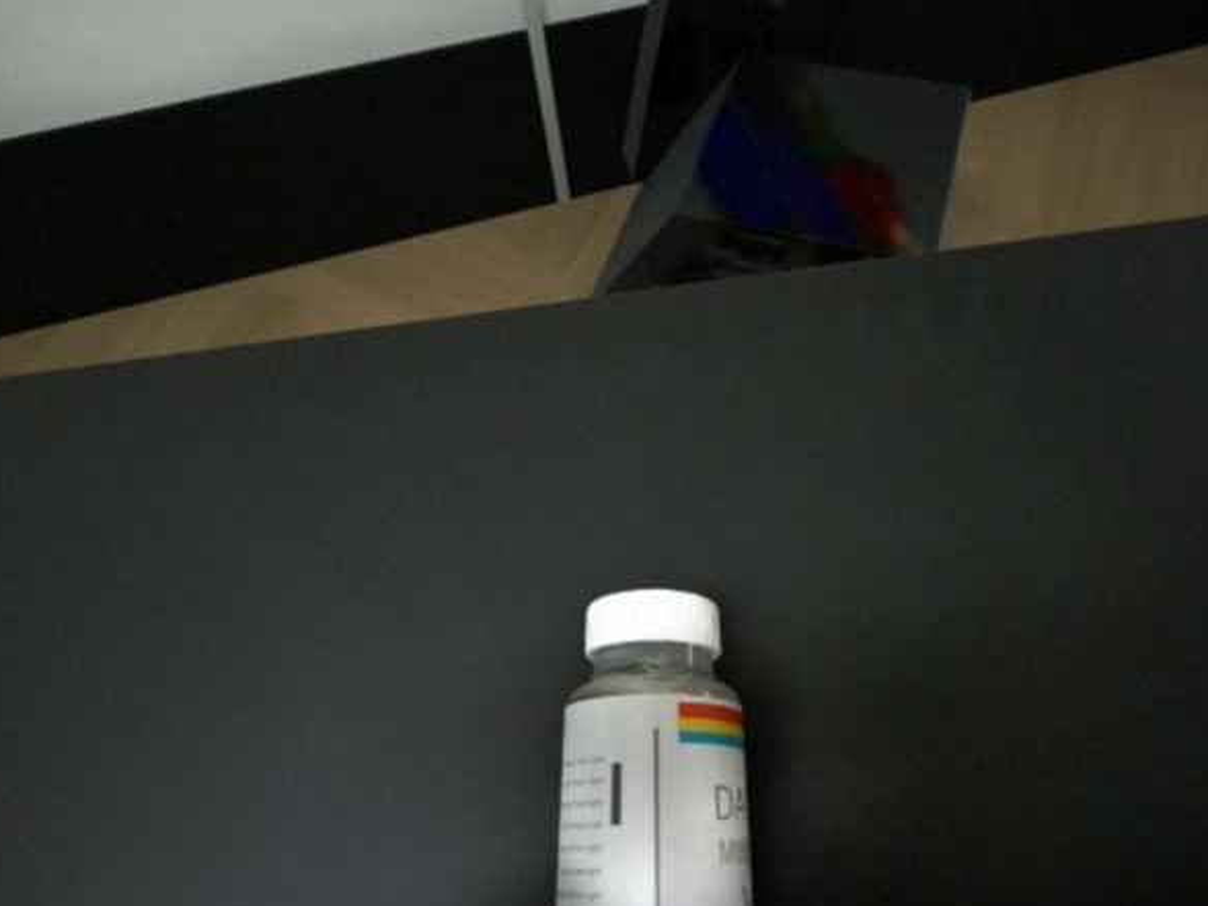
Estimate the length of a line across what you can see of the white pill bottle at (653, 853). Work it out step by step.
True span ≈ 4.7 cm
Edges: (559, 853), (749, 853)
Span in pixels = 749 − 559 = 190 px
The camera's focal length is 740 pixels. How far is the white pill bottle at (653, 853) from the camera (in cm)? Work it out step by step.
Distance = focal length × true span ÷ span in pixels = 740 × 4.7 ÷ 190 = 18.3 cm
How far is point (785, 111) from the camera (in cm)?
93.1
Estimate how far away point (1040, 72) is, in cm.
144.0
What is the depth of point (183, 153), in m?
1.057
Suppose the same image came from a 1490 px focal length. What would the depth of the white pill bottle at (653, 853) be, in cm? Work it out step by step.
Distance = focal length × true span ÷ span in pixels = 1490 × 4.7 ÷ 190 = 36.9 cm
